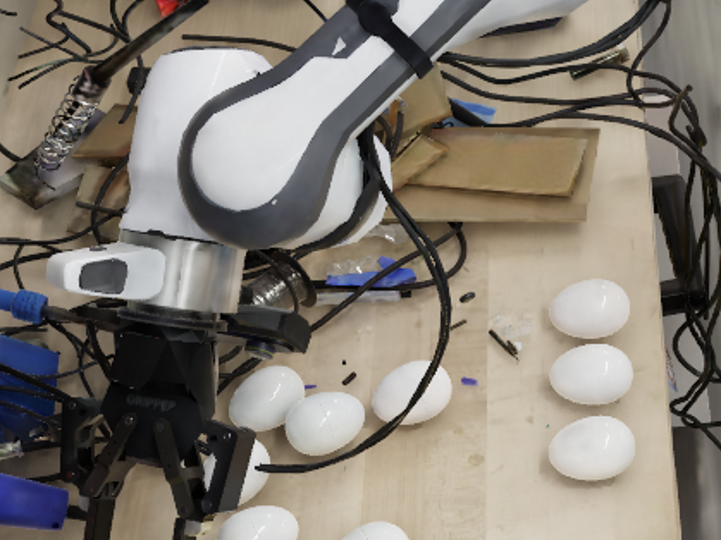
> What depth does the camera see the white egg at (253, 530) at (metres)? No need to be exact. Just the number.
1.5
> Which is closer to where the photo was taken from, pixel (16, 499) or the cardboard sheet at (520, 172)?
pixel (16, 499)
> Which is more close to camera, pixel (52, 153) or pixel (443, 341)?
pixel (443, 341)
> Compute the depth difference, the soldering iron stand at (55, 174) minus pixel (415, 473). In metres, please. No need to be exact. Just the number.
0.3
> Tell me how far into the scene pixel (59, 79) sits, measured from the camera. In metres, please. No need to be exact. Just the number.
2.1
> Judging from the image, how far is the white egg at (253, 530) from pixel (52, 153) (metres)? No need to be exact. Just the number.
0.5
> how far away is pixel (374, 327) from the camera in this shot
In metres, please. No need to be exact. Just the number.
1.7
